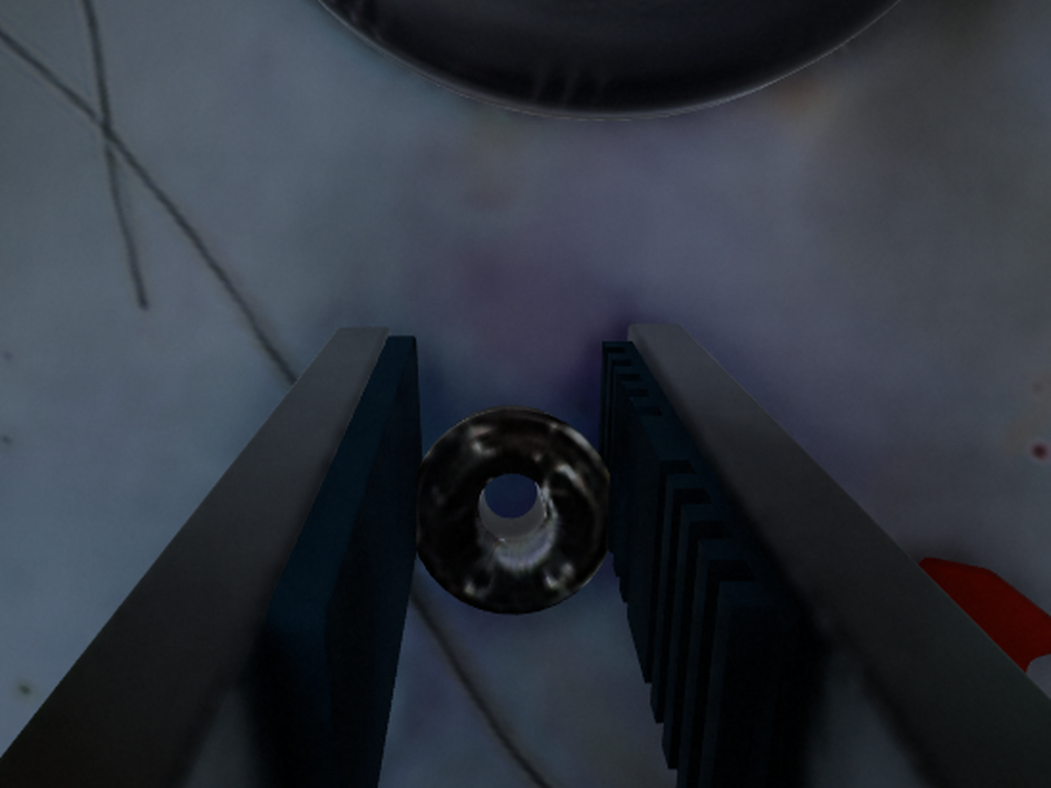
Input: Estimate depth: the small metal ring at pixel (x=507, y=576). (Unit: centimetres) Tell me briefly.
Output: 7.7 cm from the camera.
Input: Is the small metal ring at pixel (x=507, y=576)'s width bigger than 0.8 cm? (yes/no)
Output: Yes
